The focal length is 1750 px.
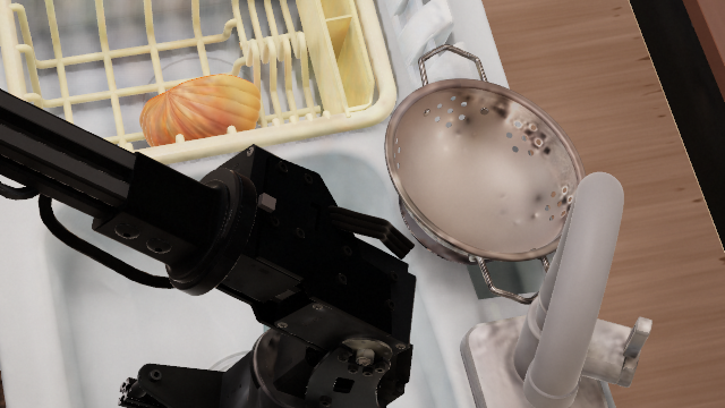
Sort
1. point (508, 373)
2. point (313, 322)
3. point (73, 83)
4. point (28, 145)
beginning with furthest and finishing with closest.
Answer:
point (73, 83)
point (508, 373)
point (313, 322)
point (28, 145)

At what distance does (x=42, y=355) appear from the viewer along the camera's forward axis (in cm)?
79.6

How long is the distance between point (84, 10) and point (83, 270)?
0.494 ft

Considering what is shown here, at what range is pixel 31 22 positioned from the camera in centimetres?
93.8

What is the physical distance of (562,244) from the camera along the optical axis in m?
0.71

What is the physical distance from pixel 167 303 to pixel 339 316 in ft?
0.81

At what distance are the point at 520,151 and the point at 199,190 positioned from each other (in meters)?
0.26

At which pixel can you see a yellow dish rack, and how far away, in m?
[340,54], 0.920 m

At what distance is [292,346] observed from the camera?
2.326ft

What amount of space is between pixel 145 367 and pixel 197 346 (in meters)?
0.13

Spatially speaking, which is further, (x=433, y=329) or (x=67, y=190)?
(x=433, y=329)

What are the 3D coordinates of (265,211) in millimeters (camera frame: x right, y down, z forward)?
(-35, 3, 640)

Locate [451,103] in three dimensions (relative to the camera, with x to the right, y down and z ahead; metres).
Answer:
(0.043, -0.048, 0.847)

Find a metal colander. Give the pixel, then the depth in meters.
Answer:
[466,162], 0.856 meters

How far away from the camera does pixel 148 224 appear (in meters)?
0.62

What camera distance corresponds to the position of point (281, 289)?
2.138ft

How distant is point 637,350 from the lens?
754 mm

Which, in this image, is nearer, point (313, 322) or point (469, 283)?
point (313, 322)

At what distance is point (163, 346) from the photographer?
870mm
